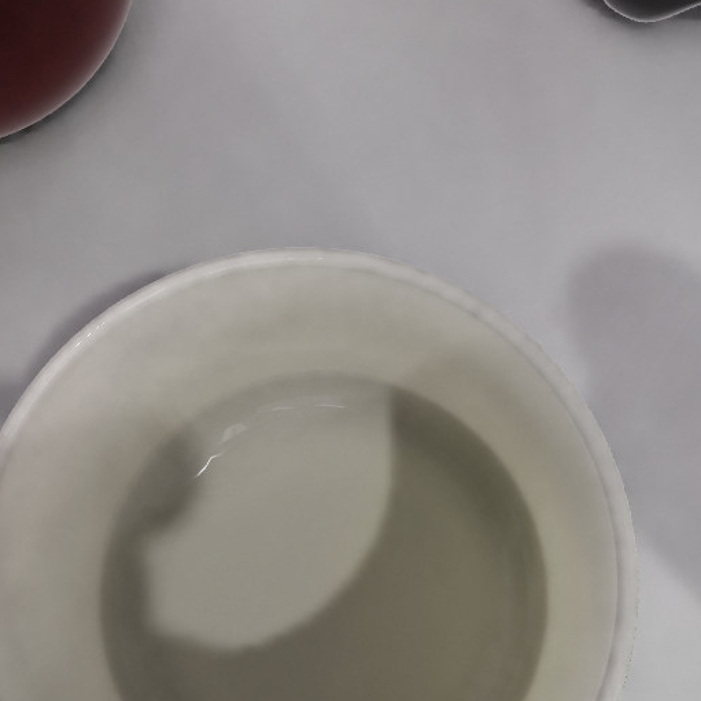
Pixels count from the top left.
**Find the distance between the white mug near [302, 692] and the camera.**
That's 18.5 cm.

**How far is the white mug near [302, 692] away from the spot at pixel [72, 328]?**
It's about 9.3 cm.

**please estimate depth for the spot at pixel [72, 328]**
It's 22.4 cm away.

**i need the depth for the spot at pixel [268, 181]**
23.2 cm.

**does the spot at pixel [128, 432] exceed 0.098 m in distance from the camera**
yes

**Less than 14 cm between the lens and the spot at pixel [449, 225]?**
no

